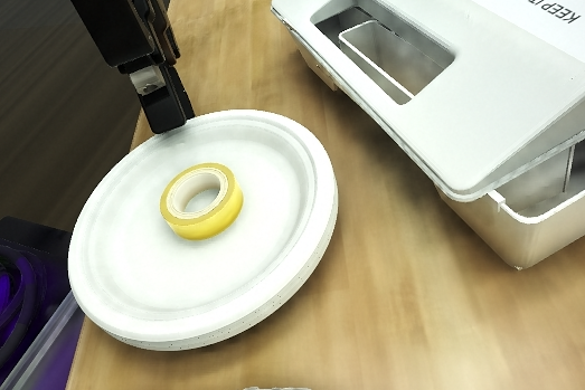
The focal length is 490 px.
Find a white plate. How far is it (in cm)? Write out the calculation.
Position in the image: (200, 294)
Edge pixels: (82, 311), (325, 150)
Apparent span = √((325 - 82)² + (311 - 150)²) = 291 px
True span ≈ 14.7 cm
Distance from the camera = focal length · true span / apparent span = 490 · 14.7 / 291 = 24.8 cm
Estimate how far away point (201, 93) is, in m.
0.388
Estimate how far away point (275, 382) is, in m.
0.215
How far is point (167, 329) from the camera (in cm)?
21.9
